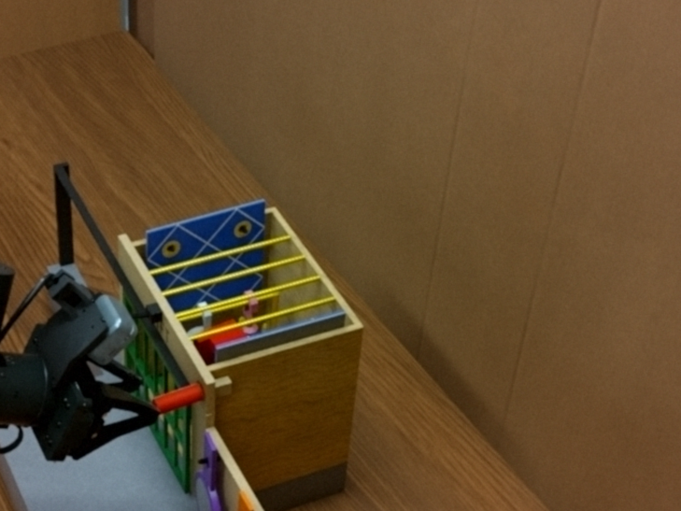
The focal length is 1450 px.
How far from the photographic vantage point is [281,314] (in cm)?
130.0

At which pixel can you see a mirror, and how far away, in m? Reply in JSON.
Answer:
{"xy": [201, 486], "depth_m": 1.268}

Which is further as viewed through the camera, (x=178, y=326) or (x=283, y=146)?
(x=283, y=146)

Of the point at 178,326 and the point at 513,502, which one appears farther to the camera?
the point at 513,502

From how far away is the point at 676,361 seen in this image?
1.205m

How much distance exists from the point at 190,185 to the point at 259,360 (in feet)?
1.933

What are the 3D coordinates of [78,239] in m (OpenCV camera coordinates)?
(-0.311, -0.019, 1.706)

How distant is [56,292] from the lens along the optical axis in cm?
111.2

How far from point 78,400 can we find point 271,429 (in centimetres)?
25.8

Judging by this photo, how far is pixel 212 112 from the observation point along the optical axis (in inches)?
74.20

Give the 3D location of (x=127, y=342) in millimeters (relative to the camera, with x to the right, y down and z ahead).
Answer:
(-166, 68, 1121)

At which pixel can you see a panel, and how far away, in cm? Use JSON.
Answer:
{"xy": [257, 344], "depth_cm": 125.1}

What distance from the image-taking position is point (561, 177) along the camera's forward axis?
127.2 centimetres

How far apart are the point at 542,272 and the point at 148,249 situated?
367mm

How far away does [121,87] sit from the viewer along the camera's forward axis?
1.964 m

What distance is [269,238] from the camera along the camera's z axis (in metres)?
1.433

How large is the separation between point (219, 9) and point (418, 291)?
0.475m

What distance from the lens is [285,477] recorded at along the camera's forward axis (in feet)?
4.512

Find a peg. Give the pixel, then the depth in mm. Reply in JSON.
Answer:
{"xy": [192, 395], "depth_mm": 1233}

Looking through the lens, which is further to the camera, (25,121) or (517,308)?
(25,121)
